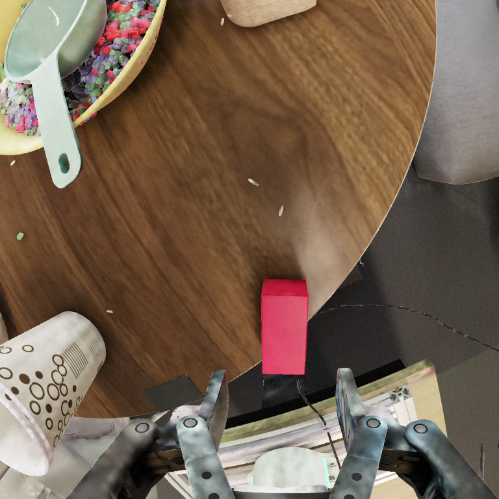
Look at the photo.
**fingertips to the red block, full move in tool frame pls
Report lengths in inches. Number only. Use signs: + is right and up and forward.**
[0.2, 0.9, 1.7]

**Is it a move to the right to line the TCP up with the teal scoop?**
no

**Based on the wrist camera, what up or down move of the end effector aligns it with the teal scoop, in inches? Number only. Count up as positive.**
7.5

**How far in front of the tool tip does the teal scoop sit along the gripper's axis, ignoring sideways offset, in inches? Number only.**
0.4

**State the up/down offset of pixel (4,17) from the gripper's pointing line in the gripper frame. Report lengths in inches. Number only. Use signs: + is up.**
9.5

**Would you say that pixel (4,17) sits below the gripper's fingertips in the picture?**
no

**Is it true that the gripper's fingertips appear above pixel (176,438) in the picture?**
yes

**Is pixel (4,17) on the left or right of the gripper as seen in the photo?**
left

